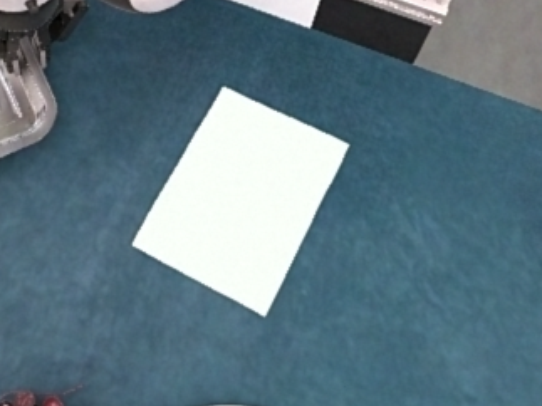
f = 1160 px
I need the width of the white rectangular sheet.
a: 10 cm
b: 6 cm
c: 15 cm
c
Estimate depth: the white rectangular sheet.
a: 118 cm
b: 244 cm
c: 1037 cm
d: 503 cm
a
